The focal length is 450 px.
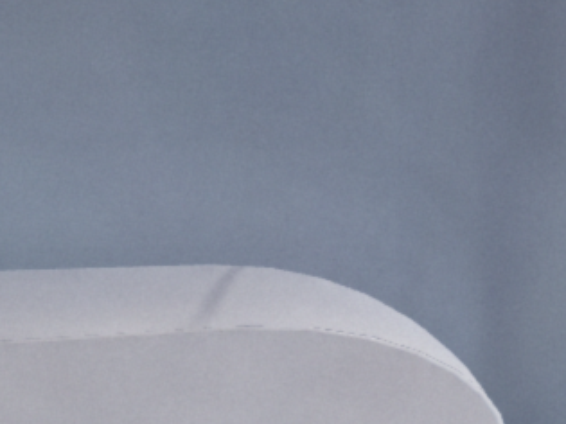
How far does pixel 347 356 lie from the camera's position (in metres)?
0.080

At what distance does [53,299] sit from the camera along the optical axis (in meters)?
0.081

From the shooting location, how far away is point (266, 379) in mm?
80

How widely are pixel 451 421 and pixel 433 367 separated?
22 mm

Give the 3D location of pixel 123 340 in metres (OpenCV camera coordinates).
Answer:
(-0.024, 0.022, 0.073)

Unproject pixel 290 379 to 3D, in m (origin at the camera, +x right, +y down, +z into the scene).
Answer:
(0.002, 0.033, 0.081)

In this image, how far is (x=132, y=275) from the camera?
0.091 meters

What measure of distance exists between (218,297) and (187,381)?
1.6cm

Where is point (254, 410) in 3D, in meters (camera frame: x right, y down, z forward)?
(-0.005, 0.040, 0.084)

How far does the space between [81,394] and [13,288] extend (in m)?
0.021

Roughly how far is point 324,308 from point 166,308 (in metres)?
0.027

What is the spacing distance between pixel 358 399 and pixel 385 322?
1.7 cm

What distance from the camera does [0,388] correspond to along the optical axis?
7.5 cm

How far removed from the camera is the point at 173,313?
77 millimetres

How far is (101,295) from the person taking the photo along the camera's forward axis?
8.2 cm

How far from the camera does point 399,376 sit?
0.277ft

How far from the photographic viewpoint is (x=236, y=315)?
0.250 ft
